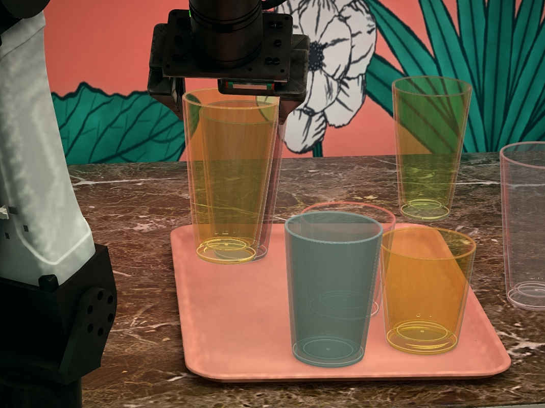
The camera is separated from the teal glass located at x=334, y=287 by 1.43 m.
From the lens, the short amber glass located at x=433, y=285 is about 1.46 m away.
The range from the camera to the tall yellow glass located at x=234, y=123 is 1.47 m.
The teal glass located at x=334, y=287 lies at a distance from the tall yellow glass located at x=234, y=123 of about 0.16 m.
